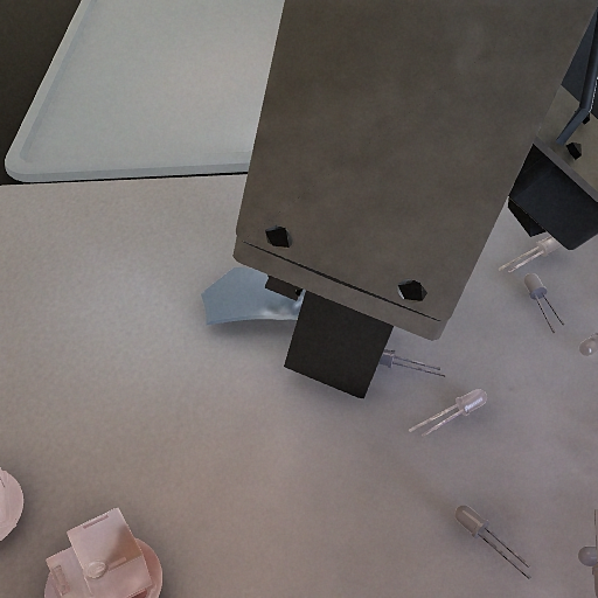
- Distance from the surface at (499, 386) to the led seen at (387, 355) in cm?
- approximately 3.5 cm
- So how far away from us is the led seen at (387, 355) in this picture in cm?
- approximately 29.6 cm
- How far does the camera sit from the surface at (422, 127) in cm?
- approximately 15.6 cm
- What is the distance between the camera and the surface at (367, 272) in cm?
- approximately 17.9 cm
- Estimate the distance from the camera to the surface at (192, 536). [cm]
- approximately 25.9 cm
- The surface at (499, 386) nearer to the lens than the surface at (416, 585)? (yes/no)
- no
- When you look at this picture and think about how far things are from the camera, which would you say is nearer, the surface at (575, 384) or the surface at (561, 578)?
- the surface at (561, 578)
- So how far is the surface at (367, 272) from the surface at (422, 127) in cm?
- approximately 3.4 cm
